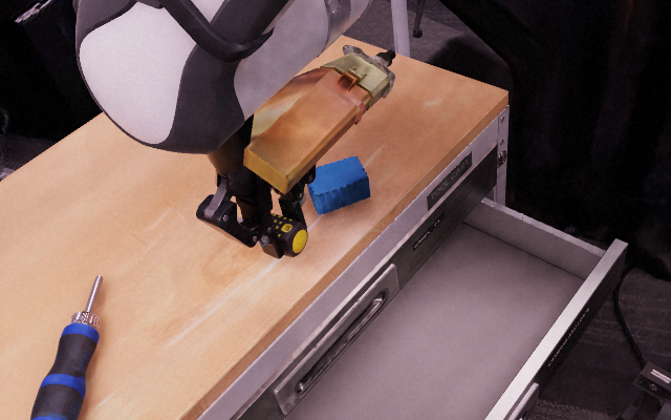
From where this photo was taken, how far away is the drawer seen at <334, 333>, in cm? 72.8
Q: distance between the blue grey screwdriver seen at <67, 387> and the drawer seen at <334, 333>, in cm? 27.1
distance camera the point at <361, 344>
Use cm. 86.6
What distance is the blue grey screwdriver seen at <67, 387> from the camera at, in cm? 59.5
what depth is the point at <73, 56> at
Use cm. 223.8
